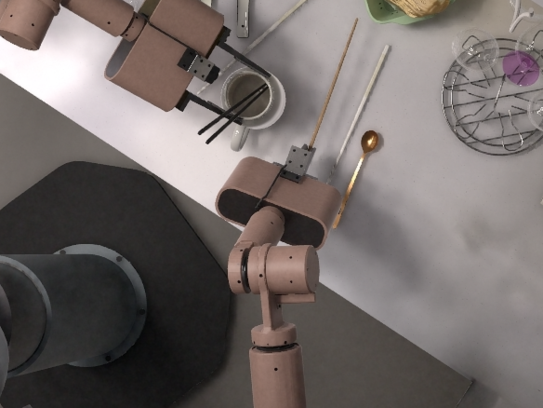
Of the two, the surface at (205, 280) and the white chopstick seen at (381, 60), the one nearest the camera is the white chopstick seen at (381, 60).
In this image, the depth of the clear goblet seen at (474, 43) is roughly 3.22 metres.
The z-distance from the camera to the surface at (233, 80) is 3.23 metres.
